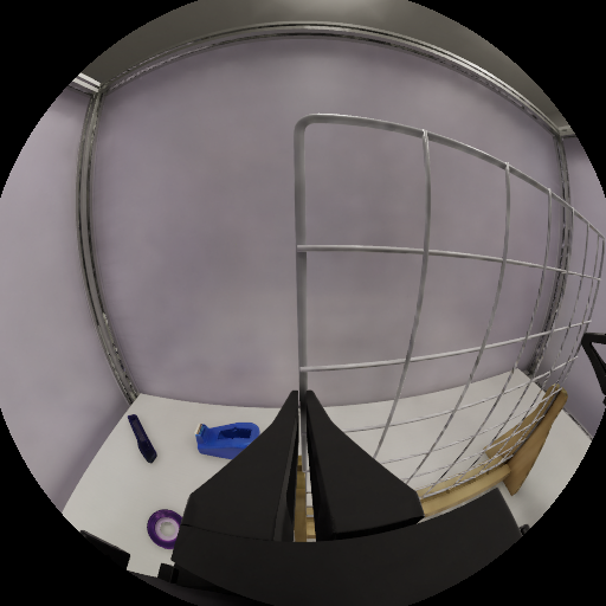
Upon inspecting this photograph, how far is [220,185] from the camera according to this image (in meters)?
0.29

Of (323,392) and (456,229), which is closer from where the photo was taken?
(456,229)

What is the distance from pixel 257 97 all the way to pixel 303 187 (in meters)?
0.34

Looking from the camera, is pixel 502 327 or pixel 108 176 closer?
pixel 108 176

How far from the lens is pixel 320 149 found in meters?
0.27

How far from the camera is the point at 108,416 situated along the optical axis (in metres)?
0.32

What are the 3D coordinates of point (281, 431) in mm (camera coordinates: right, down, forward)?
(-7, 41, 61)

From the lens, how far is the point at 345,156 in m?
0.28

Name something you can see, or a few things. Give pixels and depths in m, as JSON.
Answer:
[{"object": "dark purple utility knife", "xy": [149, 452], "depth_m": 0.269}, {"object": "white wire grid panel", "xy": [300, 251], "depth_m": 0.075}, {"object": "purple tape roll", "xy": [166, 513], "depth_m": 0.173}]

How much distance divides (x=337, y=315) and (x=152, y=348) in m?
0.38

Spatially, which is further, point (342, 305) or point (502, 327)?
point (502, 327)

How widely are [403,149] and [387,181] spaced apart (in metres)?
0.07

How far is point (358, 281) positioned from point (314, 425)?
30.0 cm

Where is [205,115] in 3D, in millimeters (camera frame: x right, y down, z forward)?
(-160, -307, 244)

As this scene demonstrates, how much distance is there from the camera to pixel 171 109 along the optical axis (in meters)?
0.23

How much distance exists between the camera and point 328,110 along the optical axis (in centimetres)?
25.0

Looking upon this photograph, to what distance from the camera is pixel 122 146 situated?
0.24m

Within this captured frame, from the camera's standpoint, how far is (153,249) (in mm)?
317
